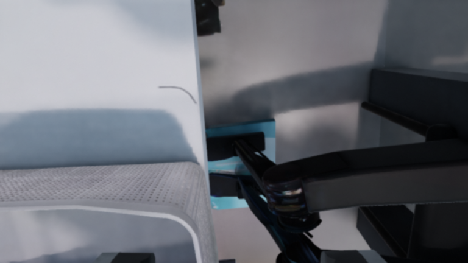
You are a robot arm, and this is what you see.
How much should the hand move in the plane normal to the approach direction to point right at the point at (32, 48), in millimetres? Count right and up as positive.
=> [-208, 113]
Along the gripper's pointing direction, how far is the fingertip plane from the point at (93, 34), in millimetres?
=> 208
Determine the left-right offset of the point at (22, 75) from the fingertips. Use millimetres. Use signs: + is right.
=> -224
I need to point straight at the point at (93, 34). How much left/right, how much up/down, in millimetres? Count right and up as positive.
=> [-144, 126]
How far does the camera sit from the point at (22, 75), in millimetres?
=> 301
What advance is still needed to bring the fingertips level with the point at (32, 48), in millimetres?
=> 210
